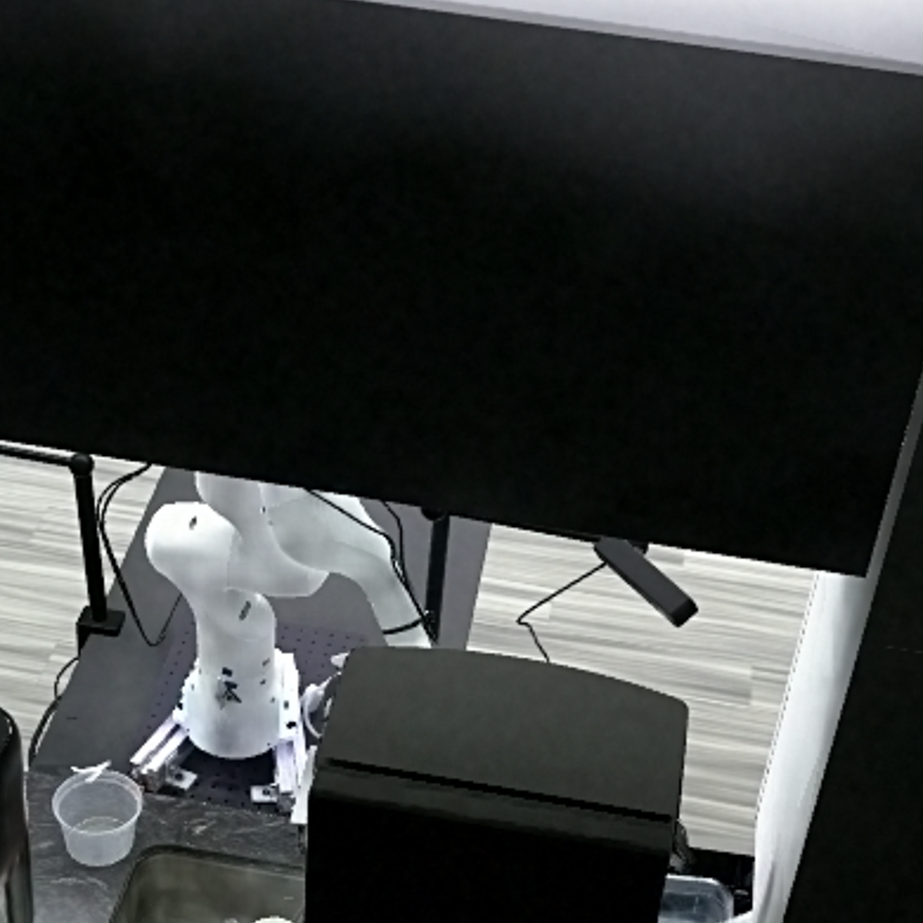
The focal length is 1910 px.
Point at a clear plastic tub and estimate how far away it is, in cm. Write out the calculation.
Position in the image: (91, 841)
Endpoints: (97, 769), (97, 866)
Size in pixels = 866 - 769 = 97 px
True size ≈ 13.1 cm
Depth = focal length · true size / size in pixels = 1910 · 13.1 / 97 = 257.9 cm
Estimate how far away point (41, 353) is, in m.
1.437
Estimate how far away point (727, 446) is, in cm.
138.0
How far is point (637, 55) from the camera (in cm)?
121.4
